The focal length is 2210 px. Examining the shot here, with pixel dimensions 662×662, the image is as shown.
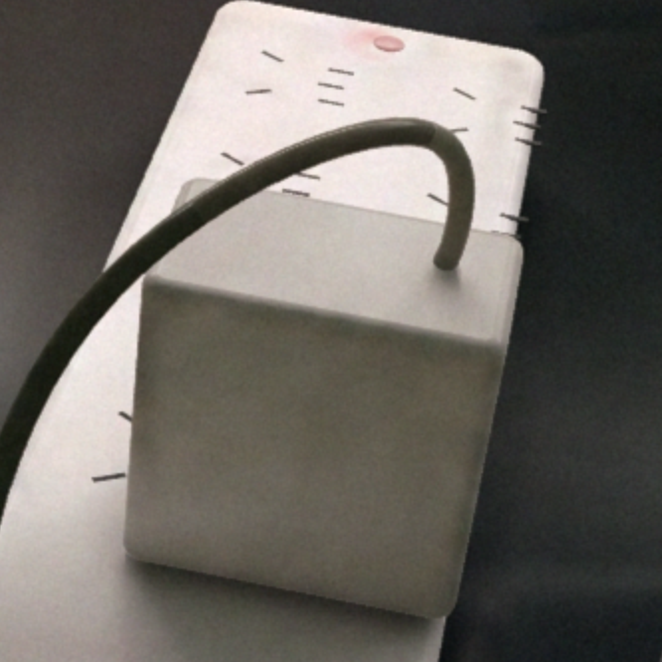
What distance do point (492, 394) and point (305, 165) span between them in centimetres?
5.3

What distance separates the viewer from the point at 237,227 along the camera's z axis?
322 mm

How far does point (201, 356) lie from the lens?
0.315 m

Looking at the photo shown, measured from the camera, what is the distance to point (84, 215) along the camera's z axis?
1.521 ft

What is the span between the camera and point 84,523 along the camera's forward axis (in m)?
0.348

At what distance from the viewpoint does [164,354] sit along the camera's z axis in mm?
316

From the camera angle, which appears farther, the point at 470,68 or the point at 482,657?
the point at 470,68

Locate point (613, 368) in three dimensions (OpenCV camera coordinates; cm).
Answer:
(5.6, 0.8, 44.2)

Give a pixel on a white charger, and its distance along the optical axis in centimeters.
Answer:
(350, 412), 31.6 centimeters

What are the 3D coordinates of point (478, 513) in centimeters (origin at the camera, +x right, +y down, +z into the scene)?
(2.7, 3.3, 40.3)

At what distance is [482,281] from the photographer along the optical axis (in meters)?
0.319

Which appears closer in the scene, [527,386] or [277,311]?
[277,311]

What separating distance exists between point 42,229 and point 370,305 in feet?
0.531

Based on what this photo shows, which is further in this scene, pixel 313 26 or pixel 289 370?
pixel 313 26

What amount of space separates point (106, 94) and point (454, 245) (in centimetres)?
20.6

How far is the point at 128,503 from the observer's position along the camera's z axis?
1.101ft

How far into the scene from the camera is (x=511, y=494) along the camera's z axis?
0.408 m

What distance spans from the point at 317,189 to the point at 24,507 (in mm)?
108
